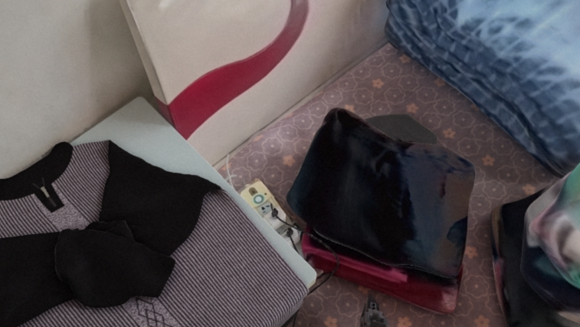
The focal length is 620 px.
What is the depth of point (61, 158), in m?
1.158
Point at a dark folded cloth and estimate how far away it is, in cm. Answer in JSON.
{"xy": [351, 186], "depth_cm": 119.7}
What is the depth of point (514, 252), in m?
1.143
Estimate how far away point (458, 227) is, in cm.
116.0
